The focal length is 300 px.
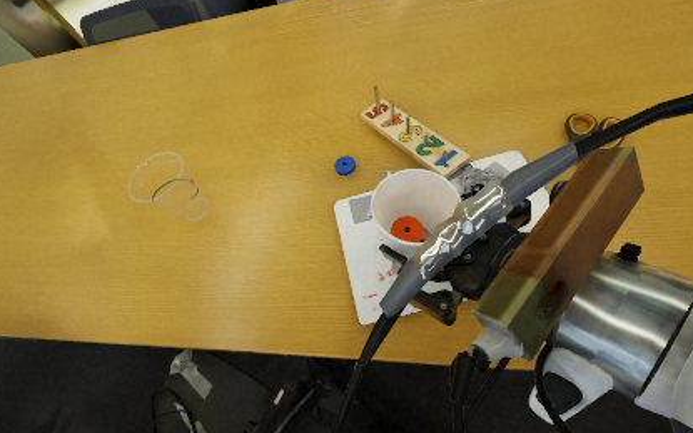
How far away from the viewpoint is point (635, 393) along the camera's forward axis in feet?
0.60

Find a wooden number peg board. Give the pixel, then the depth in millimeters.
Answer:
(445, 159), 467 millimeters

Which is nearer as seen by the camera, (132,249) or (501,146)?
(501,146)

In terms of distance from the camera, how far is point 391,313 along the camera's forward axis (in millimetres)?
103

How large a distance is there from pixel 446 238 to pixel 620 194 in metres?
0.15

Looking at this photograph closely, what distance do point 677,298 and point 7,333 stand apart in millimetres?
870

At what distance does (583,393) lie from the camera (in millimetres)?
205

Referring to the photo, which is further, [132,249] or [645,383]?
[132,249]

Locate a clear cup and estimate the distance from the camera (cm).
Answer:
(172,196), 45.8 cm

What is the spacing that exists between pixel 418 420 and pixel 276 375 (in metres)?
0.62

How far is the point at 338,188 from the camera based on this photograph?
0.52 m

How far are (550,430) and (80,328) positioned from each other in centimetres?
142.7

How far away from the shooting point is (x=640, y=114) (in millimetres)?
83

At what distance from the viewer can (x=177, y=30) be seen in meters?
0.91

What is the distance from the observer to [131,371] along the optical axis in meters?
1.46

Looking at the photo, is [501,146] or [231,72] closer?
[501,146]

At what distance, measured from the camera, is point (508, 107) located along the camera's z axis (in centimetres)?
52.6

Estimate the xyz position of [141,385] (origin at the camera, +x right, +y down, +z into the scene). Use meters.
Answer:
(-1.011, 0.830, 1.414)

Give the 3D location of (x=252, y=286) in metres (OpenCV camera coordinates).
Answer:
(-0.146, 0.110, 0.458)
